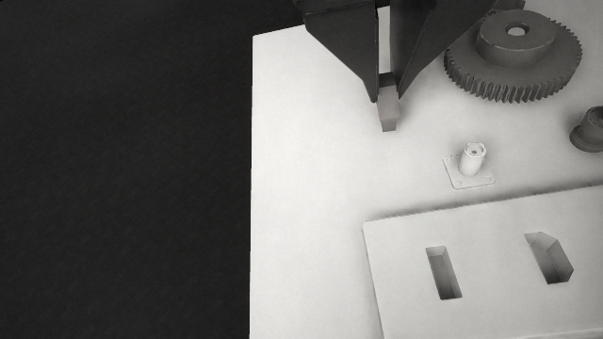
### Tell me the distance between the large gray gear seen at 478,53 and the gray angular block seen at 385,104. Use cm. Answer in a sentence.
Going straight from the large gray gear seen at 478,53 to the gray angular block seen at 385,104 covers 6.4 cm.

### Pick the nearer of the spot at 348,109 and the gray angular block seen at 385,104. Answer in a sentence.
Comparing the spot at 348,109 and the gray angular block seen at 385,104, the smaller distance from the camera belongs to the gray angular block seen at 385,104.

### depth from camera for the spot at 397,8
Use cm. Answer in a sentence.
The picture puts the spot at 397,8 at a depth of 14.2 cm.

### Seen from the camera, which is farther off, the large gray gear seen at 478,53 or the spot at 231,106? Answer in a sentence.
Between the large gray gear seen at 478,53 and the spot at 231,106, the object deeper in the scene is the spot at 231,106.

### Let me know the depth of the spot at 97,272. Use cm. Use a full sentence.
The camera's distance to the spot at 97,272 comes out to 17.2 cm.

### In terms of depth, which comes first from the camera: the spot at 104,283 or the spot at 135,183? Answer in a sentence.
Looking at the spot at 104,283 and the spot at 135,183, the camera sits closer to the spot at 104,283.

